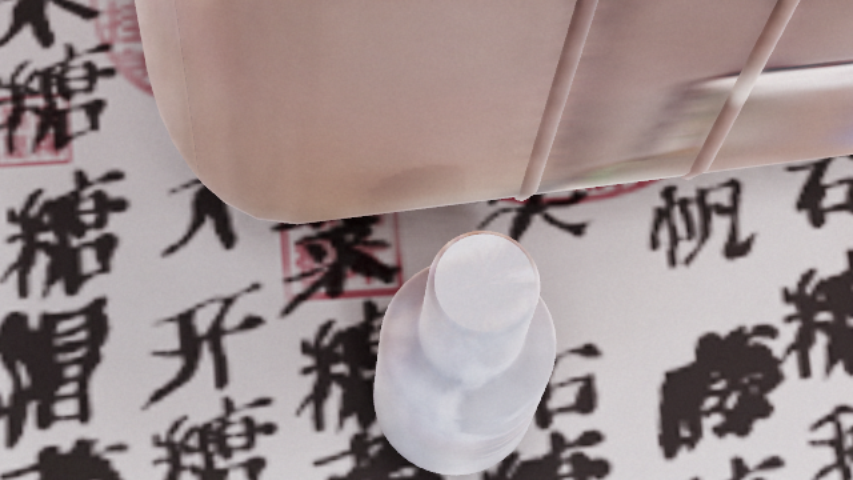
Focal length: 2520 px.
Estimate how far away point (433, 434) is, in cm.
44.5
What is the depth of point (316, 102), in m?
0.39
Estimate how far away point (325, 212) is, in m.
0.46
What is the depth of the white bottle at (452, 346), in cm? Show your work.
Real size ≈ 3.0 cm
Edge pixels: (384, 319), (546, 384)
Size in the image = √((546 - 384)² + (384 - 319)²) = 175 px
Distance = focal length × real size / size in the image = 2520 × 3.0 / 175 = 43.2 cm
